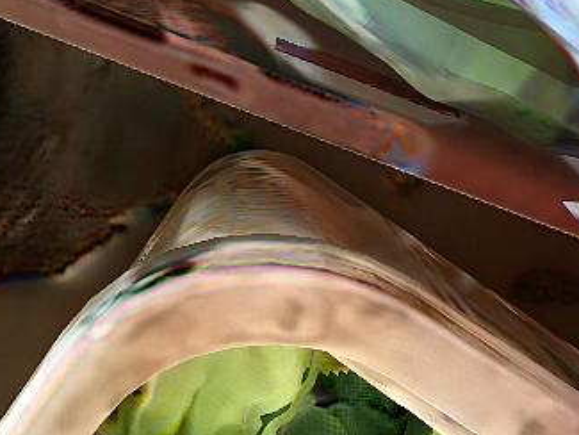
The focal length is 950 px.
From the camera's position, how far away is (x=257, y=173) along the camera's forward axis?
0.490 metres

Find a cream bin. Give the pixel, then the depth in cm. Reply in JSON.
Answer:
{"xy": [521, 387], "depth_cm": 26.0}

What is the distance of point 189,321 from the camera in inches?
9.79

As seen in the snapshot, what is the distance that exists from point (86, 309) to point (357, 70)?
0.182 metres

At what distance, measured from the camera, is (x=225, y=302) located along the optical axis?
248mm

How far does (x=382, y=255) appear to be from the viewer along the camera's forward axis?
43.3 centimetres

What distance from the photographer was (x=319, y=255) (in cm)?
25.3

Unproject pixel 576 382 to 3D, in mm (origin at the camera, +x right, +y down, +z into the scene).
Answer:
(136, 79, 470)

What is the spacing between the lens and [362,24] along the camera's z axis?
14.26 inches

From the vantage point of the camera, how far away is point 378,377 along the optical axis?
0.265 metres

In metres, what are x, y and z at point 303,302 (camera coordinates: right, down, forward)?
(0.003, 0.022, 0.249)

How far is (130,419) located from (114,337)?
9.5 centimetres

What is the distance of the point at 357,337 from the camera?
0.252 metres
